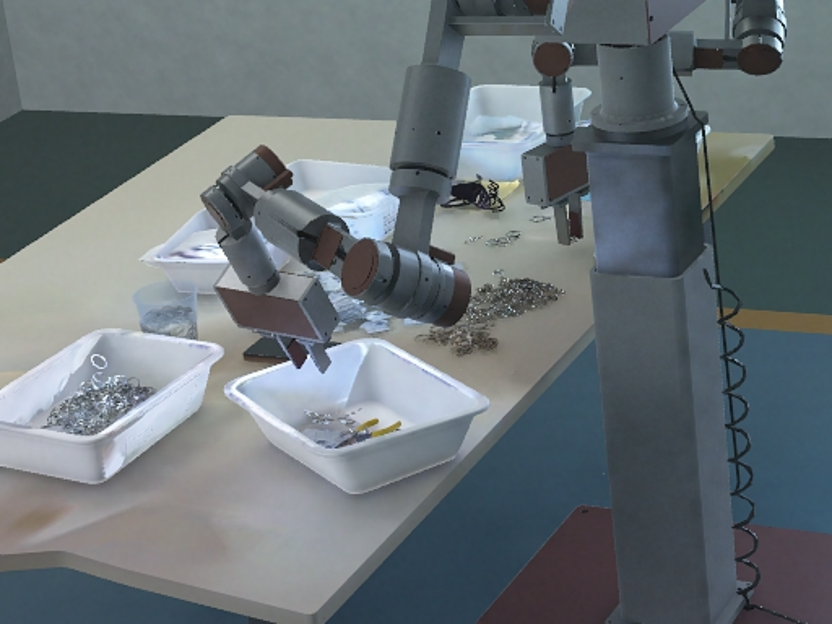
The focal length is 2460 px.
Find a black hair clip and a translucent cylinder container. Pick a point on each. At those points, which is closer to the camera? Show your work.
Black hair clip: at (470, 195), depth ≈ 421.2 cm
Translucent cylinder container: at (176, 309), depth ≈ 363.2 cm
Comparison: 363.2 < 421.2
Closer to the camera: translucent cylinder container
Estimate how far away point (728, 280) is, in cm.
574.5
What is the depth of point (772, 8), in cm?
384.7
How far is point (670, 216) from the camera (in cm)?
338.4
